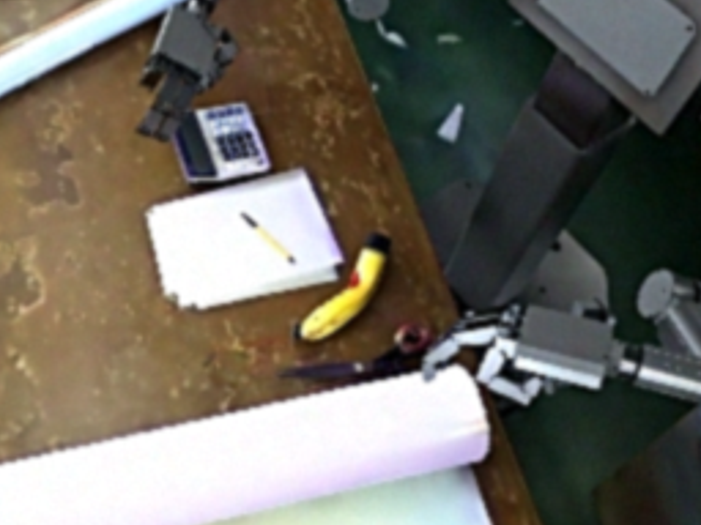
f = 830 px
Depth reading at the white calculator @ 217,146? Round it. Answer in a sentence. It's 151 cm away.
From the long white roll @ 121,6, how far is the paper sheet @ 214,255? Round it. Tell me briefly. Approximately 56 cm.
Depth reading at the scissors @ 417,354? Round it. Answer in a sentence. The scissors @ 417,354 sit about 137 cm away.
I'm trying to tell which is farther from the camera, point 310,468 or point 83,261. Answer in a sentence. Point 83,261 lies farther out.
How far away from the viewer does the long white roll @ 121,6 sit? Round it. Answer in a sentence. I'd say 159 cm.
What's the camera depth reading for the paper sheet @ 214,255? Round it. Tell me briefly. Depth: 142 cm.
